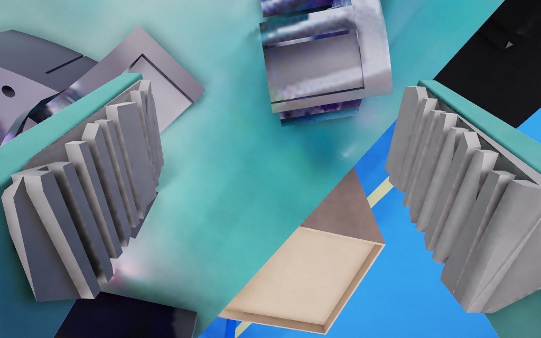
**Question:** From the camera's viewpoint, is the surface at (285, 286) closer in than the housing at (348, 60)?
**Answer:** no

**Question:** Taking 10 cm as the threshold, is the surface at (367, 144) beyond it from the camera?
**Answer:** yes

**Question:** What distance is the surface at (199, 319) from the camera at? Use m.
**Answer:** 0.276 m

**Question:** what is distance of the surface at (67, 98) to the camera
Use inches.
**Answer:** 4.9 in

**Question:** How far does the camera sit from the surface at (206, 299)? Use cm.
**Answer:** 26.1 cm

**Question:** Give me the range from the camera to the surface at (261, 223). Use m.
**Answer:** 0.215 m

